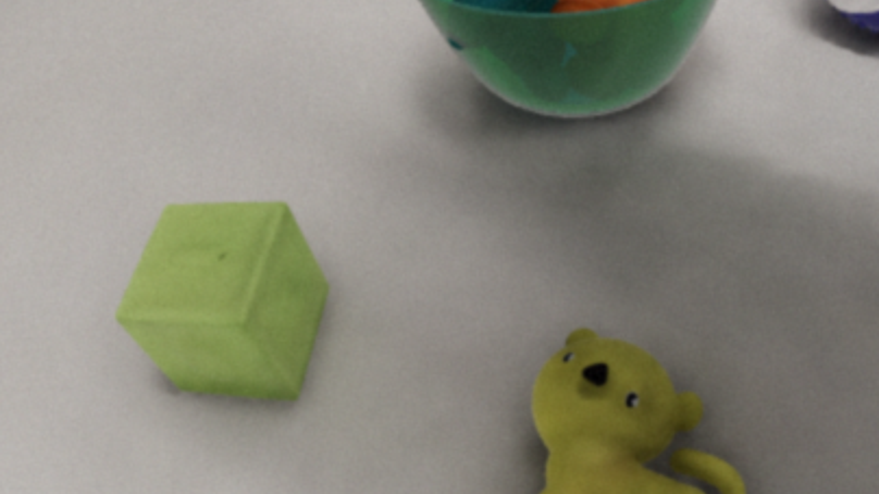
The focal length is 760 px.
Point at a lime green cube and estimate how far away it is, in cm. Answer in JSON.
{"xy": [260, 273], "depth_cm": 25.4}
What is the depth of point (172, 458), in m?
0.28
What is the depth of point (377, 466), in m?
0.26
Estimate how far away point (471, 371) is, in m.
0.28
